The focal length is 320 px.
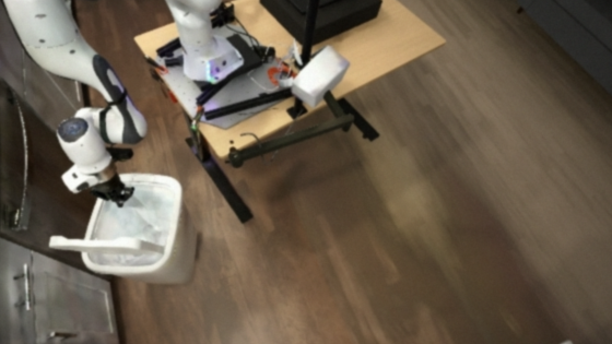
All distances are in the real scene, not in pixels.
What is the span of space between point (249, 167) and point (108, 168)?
1157 millimetres

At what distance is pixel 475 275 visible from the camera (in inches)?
73.56

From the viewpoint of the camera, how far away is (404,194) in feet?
6.78

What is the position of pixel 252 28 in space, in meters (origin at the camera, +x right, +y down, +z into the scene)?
(-0.234, -0.633, 1.411)

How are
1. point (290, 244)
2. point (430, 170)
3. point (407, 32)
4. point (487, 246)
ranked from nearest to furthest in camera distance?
point (407, 32) → point (290, 244) → point (487, 246) → point (430, 170)

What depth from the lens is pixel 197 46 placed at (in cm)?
104.6

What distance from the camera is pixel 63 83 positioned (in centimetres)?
170.4

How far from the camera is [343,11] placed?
4.597 ft

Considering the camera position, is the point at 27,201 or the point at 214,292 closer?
the point at 27,201

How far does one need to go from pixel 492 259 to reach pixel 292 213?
123.2cm

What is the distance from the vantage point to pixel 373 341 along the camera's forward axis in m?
1.63

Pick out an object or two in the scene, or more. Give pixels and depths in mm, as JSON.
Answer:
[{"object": "cabinet door", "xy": [86, 304], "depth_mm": 1223}, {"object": "drawer", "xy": [10, 303], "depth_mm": 814}, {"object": "white trash bin", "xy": [153, 240], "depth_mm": 1373}]

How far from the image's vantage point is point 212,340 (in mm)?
1533

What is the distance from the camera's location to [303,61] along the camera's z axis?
3.244ft

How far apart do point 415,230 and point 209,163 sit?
1.31 metres

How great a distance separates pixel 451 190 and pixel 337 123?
61.88 inches

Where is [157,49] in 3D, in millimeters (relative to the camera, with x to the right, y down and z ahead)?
(-576, -476, 1232)

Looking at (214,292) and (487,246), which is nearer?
(214,292)
